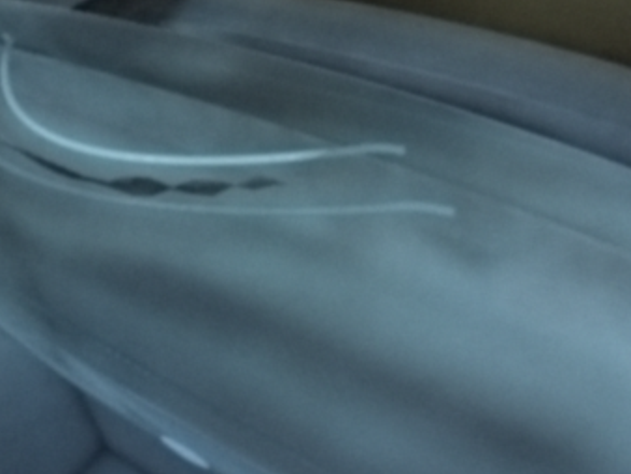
[request] How long would a straight line from the point at x=624, y=140 to the point at x=413, y=2 be, in centimetres? Return JSON.
[reply] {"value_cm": 22}
[request] Along the viewing direction, how far away is the point at x=624, y=140, in centimetres? Return JSON.
[reply] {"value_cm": 39}
[request] Between the point at x=488, y=40 and the point at x=335, y=23, what's the distance, in centimetres? Return JSON.
[reply] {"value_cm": 11}
[request] Tell which is farther away: the point at x=488, y=40 or the point at x=413, y=2. Return JSON.
[reply] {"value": "point at x=413, y=2"}
[request] What distance is the point at x=325, y=23 from the camera at, in centimetres? Return JSON.
[reply] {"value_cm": 50}
[request] Please report the distance between the lens and the point at x=335, y=23. Answer in centimetres. Return JSON.
[reply] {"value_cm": 50}
